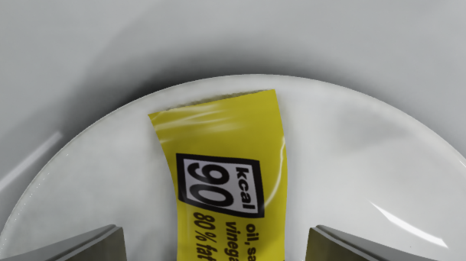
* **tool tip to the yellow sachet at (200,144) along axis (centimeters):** 1.7
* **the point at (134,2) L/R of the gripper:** left
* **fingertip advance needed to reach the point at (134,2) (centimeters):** 4.6
